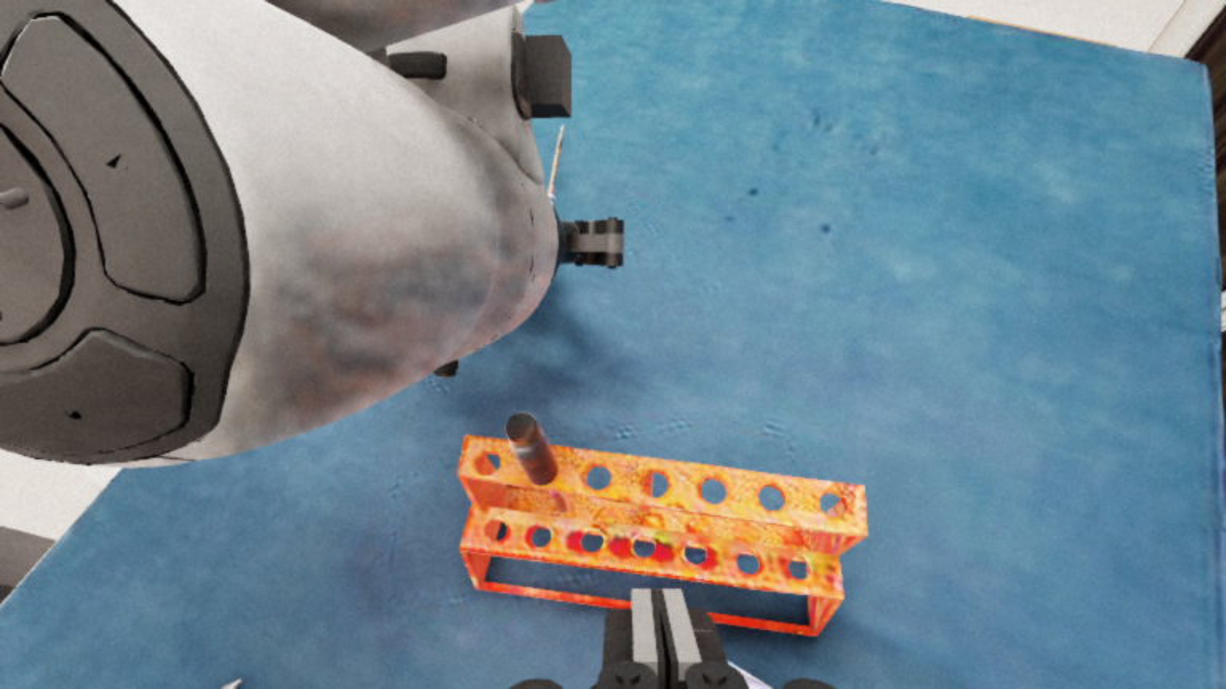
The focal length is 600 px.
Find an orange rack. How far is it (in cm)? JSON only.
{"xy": [596, 509], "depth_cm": 34.7}
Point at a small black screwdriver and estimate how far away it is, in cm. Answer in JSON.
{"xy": [525, 437], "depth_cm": 22.7}
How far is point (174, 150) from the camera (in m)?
0.07
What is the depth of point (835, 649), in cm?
30.7
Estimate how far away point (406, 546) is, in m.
0.34
